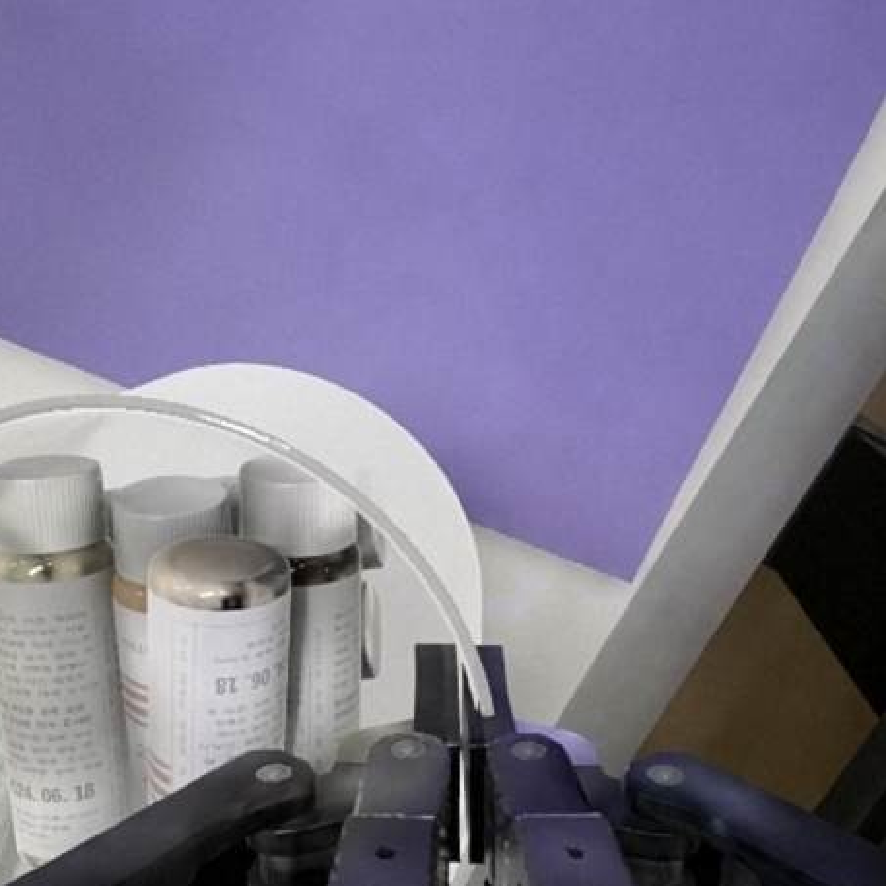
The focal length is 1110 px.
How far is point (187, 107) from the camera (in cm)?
30.9
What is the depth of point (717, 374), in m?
0.325
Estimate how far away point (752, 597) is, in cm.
111.9
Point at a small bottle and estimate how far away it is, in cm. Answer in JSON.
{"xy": [90, 770], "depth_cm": 20.9}
